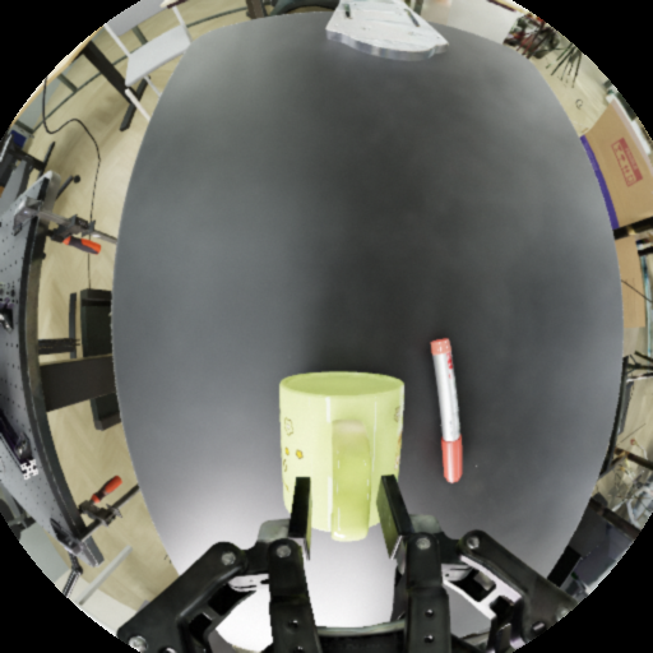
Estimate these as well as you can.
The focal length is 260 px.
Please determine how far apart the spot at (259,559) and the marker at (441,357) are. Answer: About 7.3in
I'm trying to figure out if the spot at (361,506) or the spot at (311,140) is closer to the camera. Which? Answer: The spot at (361,506)
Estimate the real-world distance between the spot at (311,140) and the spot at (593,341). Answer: About 16.3in
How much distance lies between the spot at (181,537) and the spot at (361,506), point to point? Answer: About 12.2in
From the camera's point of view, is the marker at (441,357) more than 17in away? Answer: Nope
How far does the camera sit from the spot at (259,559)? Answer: About 2.5in
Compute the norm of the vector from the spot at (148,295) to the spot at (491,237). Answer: About 13.7in
